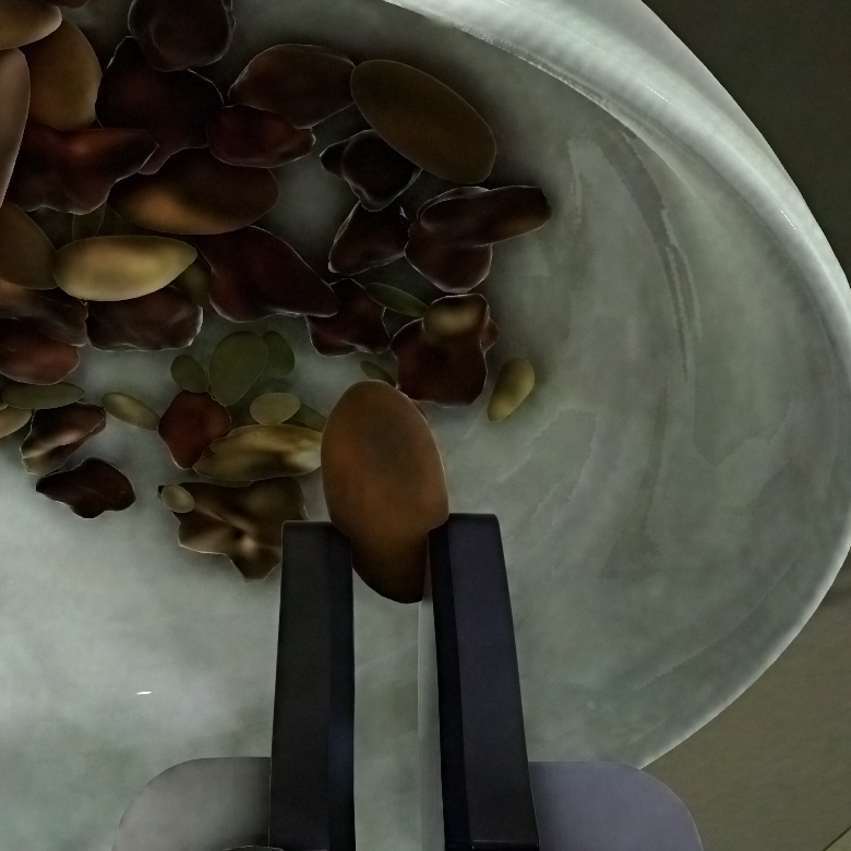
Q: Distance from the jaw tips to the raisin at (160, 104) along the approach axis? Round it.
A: 0.04 m.
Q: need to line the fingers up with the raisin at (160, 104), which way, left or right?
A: Left.
